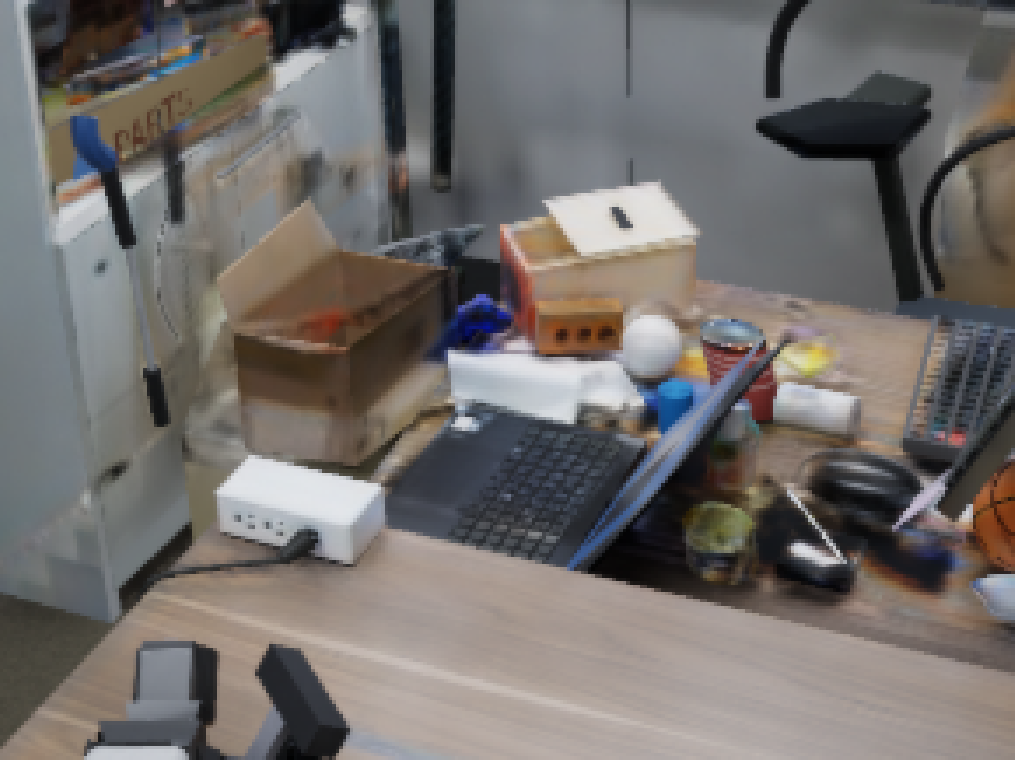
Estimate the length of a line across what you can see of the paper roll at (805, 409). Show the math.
Actual size: about 9.2 cm
Opposite edges: (773, 403), (860, 420)
Apparent size = sqrt((860 - 773)^2 + (420 - 403)^2) = 89 px
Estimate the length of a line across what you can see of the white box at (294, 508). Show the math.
Actual size: about 15.1 cm
Opposite edges: (220, 490), (381, 530)
Apparent size = sqrt((381 - 220)^2 + (530 - 490)^2) = 166 px
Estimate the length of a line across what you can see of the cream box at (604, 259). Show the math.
Actual size: about 23.6 cm
Opposite edges: (500, 277), (695, 244)
Apparent size = sqrt((695 - 500)^2 + (277 - 244)^2) = 198 px
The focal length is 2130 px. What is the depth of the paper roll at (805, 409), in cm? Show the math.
Depth = focal length * actual size / apparent size = 2130 * 9.2 / 89 = 220.2 cm
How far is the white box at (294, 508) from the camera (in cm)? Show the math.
Depth = focal length * actual size / apparent size = 2130 * 15.1 / 166 = 193.8 cm
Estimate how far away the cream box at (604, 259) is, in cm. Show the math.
Depth = focal length * actual size / apparent size = 2130 * 23.6 / 198 = 253.9 cm
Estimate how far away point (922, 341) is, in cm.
245.6
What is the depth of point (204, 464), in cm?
253.5
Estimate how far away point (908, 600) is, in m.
2.034
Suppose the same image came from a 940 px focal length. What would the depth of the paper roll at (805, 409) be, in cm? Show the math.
Depth = focal length * actual size / apparent size = 940 * 9.2 / 89 = 97.2 cm
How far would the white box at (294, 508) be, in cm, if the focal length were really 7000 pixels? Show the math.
Depth = focal length * actual size / apparent size = 7000 * 15.1 / 166 = 636.7 cm
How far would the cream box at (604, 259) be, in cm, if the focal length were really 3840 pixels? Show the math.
Depth = focal length * actual size / apparent size = 3840 * 23.6 / 198 = 457.7 cm
